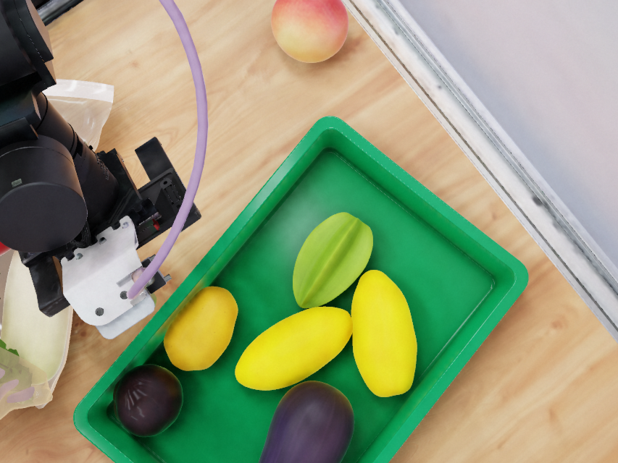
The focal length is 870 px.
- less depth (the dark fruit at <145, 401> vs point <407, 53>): the dark fruit at <145, 401>
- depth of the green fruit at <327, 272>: 31.8 in
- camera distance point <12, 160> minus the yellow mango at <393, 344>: -10.2 in
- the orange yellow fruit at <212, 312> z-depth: 31.3 in
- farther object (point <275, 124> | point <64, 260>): point <275, 124>
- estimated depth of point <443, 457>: 32.8 in
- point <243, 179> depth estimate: 34.2 in
